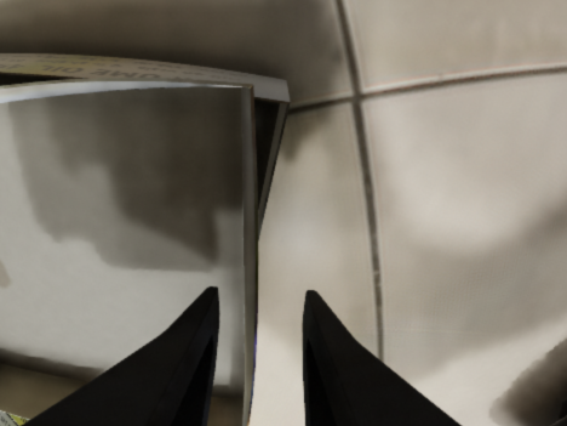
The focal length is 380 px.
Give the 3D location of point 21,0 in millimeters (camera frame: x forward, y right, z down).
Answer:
(107, -100, -84)

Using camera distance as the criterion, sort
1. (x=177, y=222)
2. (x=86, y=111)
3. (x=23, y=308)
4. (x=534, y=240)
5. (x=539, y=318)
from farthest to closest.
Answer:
(x=539, y=318)
(x=534, y=240)
(x=23, y=308)
(x=177, y=222)
(x=86, y=111)

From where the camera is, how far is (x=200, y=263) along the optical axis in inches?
5.00

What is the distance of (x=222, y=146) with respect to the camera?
10.6 cm

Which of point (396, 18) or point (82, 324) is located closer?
point (396, 18)

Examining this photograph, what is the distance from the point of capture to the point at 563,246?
174mm

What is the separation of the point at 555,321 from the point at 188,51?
26.6cm

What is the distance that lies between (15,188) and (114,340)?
7.8 cm

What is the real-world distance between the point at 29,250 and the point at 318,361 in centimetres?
11.4

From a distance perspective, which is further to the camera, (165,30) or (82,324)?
(82,324)

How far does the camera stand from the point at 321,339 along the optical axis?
82 millimetres

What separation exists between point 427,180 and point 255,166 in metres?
0.102

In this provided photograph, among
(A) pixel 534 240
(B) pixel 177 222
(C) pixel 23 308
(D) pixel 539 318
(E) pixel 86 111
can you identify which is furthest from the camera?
(D) pixel 539 318

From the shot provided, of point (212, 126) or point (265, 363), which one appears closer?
point (212, 126)

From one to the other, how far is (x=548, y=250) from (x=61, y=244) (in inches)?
9.17

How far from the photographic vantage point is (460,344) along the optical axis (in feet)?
0.683

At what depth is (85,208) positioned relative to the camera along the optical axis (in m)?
0.115

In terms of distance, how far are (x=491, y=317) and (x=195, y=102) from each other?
19.9 centimetres

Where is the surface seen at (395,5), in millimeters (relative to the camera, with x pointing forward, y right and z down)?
(118, 41, -73)

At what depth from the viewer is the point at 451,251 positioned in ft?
0.564

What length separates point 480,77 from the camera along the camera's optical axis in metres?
0.130

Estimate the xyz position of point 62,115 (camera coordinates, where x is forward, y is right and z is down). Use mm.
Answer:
(99, -66, -30)

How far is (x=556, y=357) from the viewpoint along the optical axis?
0.228 m
